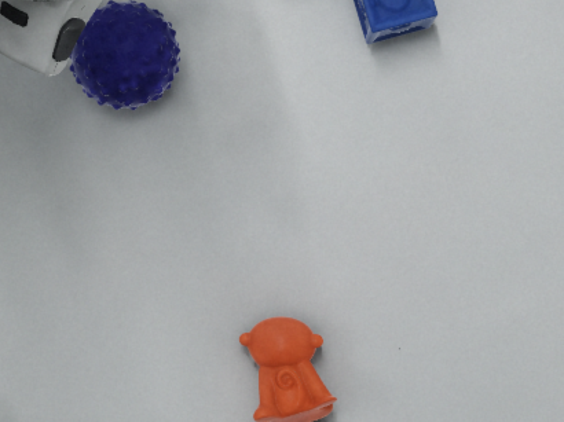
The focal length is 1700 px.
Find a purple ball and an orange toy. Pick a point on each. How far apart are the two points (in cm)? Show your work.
Purple ball: at (127, 72), depth ≈ 128.0 cm
Orange toy: at (292, 340), depth ≈ 130.0 cm
Difference in the image plane ≈ 24.0 cm
Depth difference = 130.0 - 128.0 = 2.0 cm
Straight-line distance = √(difference in the image plane² + depth difference²) = √(24.0² + 2.0²) = 24.1 cm
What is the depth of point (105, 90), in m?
1.290
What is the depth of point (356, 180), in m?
1.356
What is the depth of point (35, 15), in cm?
103.2
